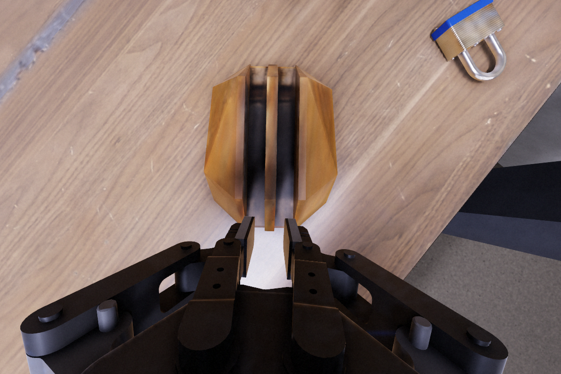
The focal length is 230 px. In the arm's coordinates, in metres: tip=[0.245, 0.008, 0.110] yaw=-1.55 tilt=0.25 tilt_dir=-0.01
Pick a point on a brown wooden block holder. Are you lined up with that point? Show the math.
Brown wooden block holder: at (285, 160)
Where the gripper would land: (269, 220)
Offset right in the picture: about 0.013 m
Offset up in the picture: about 0.062 m
Picture right, in the arm's axes = (cos(yaw), sin(yaw)) = (cos(-1.55), sin(-1.55)) = (0.021, -1.000)
Picture up, in the arm's axes = (-sin(yaw), cos(yaw)) = (1.000, 0.021)
Move = offset right * picture right + offset up * picture up = 0.013 * (0.021, -1.000) + 0.062 * (1.000, 0.021) = (0.062, -0.012) m
Goal = tip + move = (0.245, 0.008) + (0.062, -0.012) = (0.307, -0.004) m
Distance to move = sqrt(0.062^2 + (-0.012)^2) = 0.063 m
Lined up (within 0.02 m)? 0.063 >= 0.02, so no
